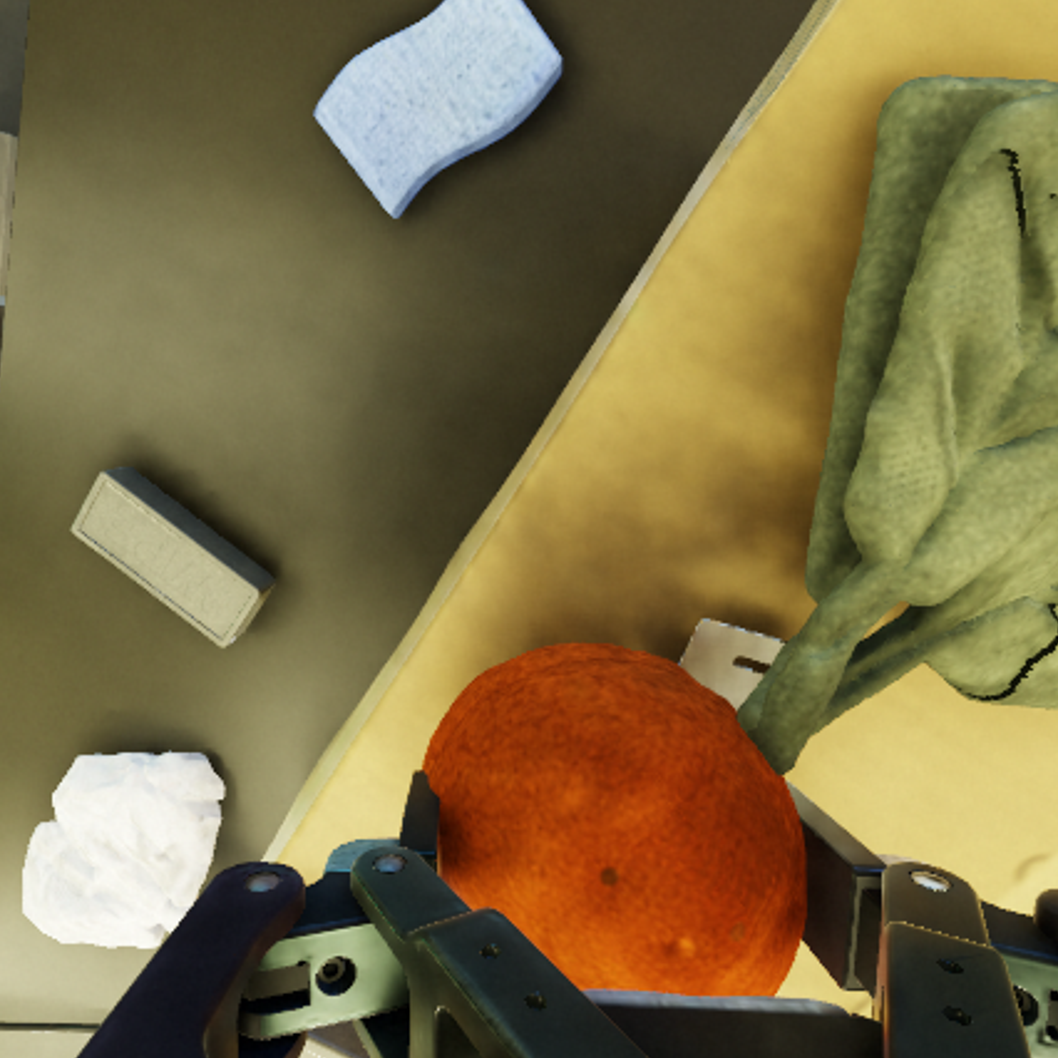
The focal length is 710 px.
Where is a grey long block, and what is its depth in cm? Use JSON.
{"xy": [150, 525], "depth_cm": 44.7}
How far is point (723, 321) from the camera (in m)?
0.148
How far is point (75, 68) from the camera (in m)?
0.407
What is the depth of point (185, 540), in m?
0.444
